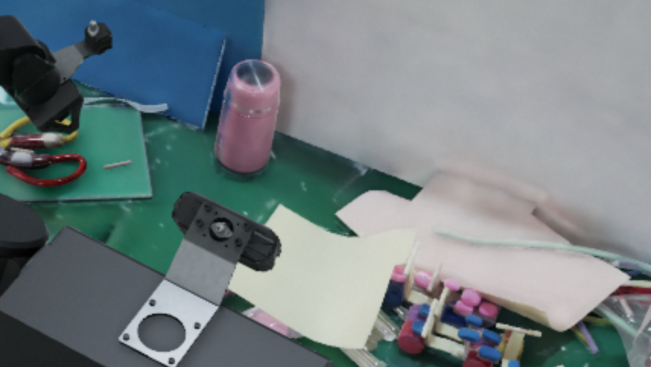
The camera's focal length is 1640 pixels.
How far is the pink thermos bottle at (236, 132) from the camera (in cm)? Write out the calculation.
True span ≈ 7.2 cm
Edges: (217, 129), (272, 139)
Span in the image = √((272 − 217)² + (139 − 129)²) = 56 px
Depth = focal length × true span ÷ span in the image = 1640 × 7.2 ÷ 56 = 210.9 cm
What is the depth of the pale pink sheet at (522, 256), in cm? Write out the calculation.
True span ≈ 32.8 cm
Edges: (365, 192), (611, 292)
Span in the image = √((611 − 365)² + (292 − 192)²) = 266 px
Depth = focal length × true span ÷ span in the image = 1640 × 32.8 ÷ 266 = 202.2 cm
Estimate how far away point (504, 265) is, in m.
2.045
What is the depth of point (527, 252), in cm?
205.4
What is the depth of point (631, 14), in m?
1.839
